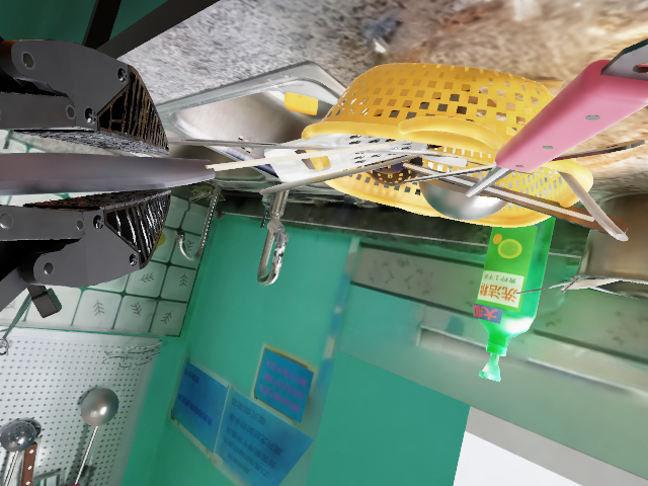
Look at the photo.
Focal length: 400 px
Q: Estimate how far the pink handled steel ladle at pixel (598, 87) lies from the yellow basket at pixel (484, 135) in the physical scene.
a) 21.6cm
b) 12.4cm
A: b) 12.4cm
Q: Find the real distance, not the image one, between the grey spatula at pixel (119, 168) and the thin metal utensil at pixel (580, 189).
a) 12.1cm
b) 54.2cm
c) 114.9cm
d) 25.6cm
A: d) 25.6cm
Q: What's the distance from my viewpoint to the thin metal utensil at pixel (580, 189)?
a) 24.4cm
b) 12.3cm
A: a) 24.4cm
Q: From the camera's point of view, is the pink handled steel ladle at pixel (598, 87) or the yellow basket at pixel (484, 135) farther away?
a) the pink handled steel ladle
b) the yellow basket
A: b) the yellow basket
